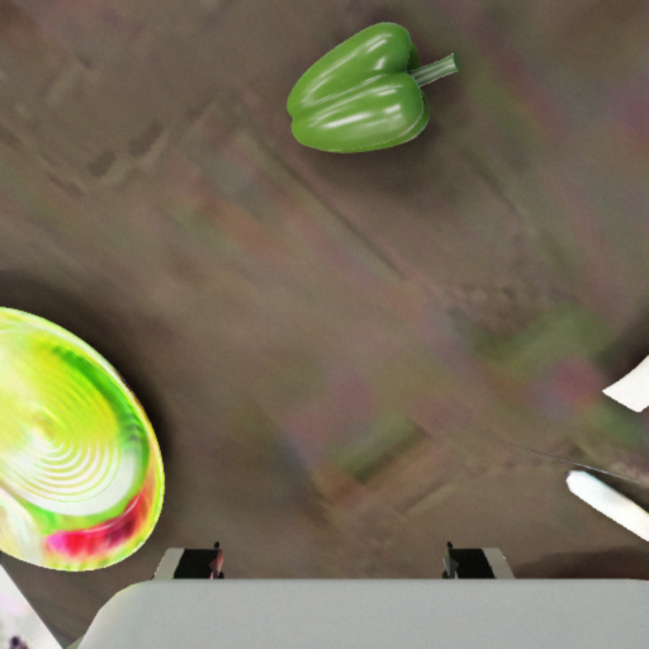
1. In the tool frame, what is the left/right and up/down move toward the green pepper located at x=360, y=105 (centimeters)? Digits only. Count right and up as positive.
(1.1, 13.9)
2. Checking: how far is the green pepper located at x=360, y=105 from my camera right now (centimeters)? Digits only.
17.5
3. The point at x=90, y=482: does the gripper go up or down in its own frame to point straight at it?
down
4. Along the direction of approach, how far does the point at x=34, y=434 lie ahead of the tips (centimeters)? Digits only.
16.9
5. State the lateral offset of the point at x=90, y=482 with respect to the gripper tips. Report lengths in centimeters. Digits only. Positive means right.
-16.1
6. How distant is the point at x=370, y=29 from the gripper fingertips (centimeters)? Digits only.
18.6
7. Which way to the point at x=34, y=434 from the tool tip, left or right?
left
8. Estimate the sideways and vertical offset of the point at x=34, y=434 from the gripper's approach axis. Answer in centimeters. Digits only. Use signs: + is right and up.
(-19.7, -4.5)
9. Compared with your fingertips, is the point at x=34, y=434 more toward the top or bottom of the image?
top
